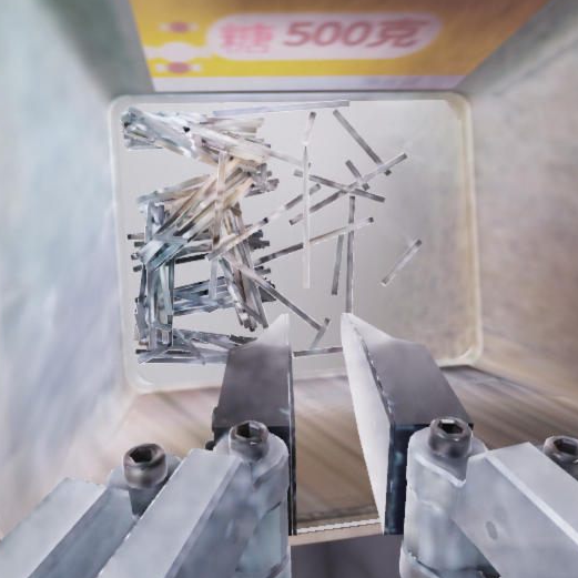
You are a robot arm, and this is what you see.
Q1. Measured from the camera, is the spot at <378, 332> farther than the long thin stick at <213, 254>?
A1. Nope

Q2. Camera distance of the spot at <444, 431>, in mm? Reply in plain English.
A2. The spot at <444, 431> sits 67 mm from the camera.

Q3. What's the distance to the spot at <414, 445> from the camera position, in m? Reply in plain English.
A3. Seen from the camera, the spot at <414, 445> lies at a depth of 0.067 m.

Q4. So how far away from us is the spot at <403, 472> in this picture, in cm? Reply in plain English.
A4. Seen from the camera, the spot at <403, 472> lies at a depth of 7.6 cm.

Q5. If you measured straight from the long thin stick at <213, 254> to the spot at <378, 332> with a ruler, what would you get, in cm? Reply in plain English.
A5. The vector from the long thin stick at <213, 254> to the spot at <378, 332> has a length of 11.6 cm.

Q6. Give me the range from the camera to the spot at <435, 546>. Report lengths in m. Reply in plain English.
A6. The camera sees the spot at <435, 546> at a depth of 0.067 m.

